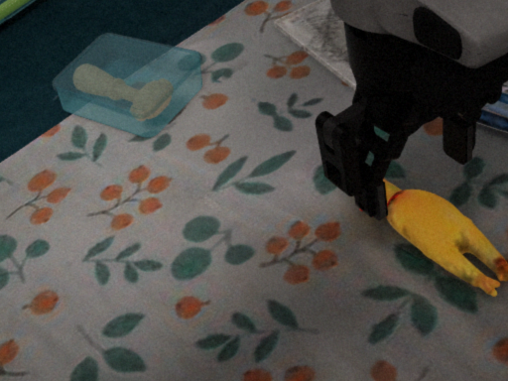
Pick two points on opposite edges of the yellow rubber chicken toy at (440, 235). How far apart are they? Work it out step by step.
Real span ≈ 4.0 cm
Edge pixels: (425, 254), (460, 212)
Apparent span = sqrt((460 - 425)^2 + (254 - 212)^2) = 55 px
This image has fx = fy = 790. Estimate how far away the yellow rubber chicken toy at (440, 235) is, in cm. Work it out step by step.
Depth = focal length * real span / apparent span = 790 * 4.0 / 55 = 57.5 cm
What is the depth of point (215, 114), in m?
0.79
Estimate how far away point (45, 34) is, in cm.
101.0
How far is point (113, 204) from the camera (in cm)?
73.9
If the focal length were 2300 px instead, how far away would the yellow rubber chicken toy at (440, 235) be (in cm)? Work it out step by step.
Depth = focal length * real span / apparent span = 2300 * 4.0 / 55 = 167.3 cm
